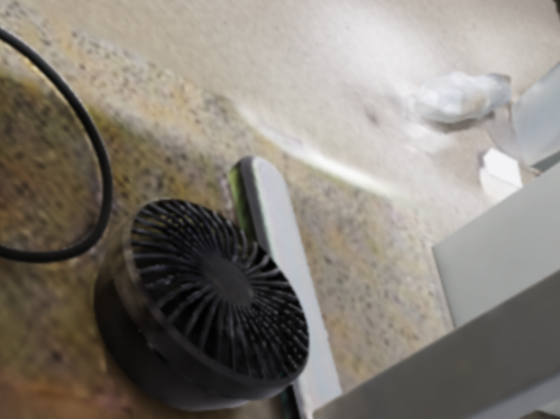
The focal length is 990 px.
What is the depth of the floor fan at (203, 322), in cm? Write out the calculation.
Actual size: about 19.3 cm
Edges: (113, 232), (275, 393)
Size in the image = sqrt((275 - 113)^2 + (393 - 232)^2) = 228 px
Depth = focal length * actual size / size in the image = 990 * 19.3 / 228 = 83.8 cm
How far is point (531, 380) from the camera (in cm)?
76.7
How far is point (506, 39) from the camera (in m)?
1.939
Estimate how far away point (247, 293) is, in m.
0.873
